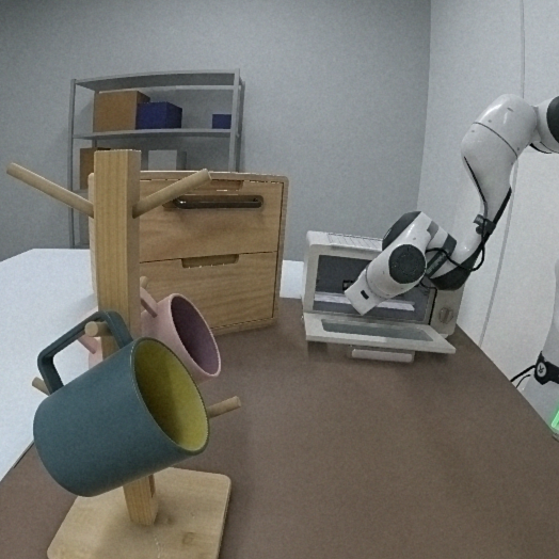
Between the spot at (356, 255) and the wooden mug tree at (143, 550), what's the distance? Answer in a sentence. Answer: The spot at (356, 255) and the wooden mug tree at (143, 550) sit about 71.2 cm from each other.
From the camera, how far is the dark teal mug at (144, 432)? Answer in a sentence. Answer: From the lens, the dark teal mug at (144, 432) is about 18.4 cm away.
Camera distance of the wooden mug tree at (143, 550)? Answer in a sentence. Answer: The depth at the wooden mug tree at (143, 550) is 27.7 cm.
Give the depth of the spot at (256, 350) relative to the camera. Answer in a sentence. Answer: In this image, the depth of the spot at (256, 350) is roughly 73.7 cm.
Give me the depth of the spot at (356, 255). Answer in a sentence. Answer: The distance from the camera to the spot at (356, 255) is 85.3 cm.
